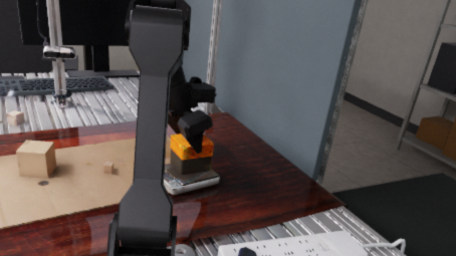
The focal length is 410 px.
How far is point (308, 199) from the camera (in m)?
0.944
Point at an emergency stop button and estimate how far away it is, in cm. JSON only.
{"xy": [193, 161], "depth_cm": 92.0}
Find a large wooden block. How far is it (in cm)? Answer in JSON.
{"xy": [33, 162], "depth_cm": 87.1}
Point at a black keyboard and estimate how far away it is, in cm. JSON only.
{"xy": [4, 89], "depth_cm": 129.6}
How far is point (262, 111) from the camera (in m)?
1.226
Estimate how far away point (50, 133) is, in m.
1.103
